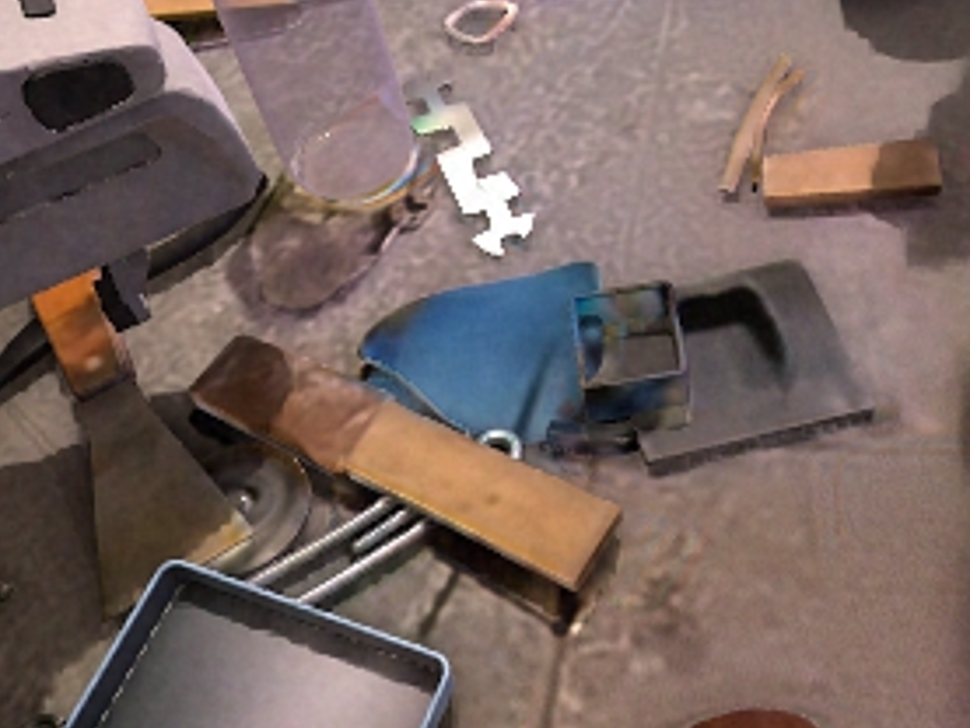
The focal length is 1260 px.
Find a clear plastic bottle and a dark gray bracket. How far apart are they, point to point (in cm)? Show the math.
Clear plastic bottle: pixel (344, 134), depth ≈ 56.2 cm
Dark gray bracket: pixel (758, 351), depth ≈ 52.8 cm
Gap in the image plane ≈ 20.3 cm
Depth gap = 56.2 − 52.8 = 3.4 cm
Total distance = √(gap in the image plane² + depth gap²) = √(20.3² + 3.4²) = 20.6 cm
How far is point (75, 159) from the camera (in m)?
0.433
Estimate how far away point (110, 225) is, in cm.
45.5
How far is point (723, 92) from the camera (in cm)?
63.6
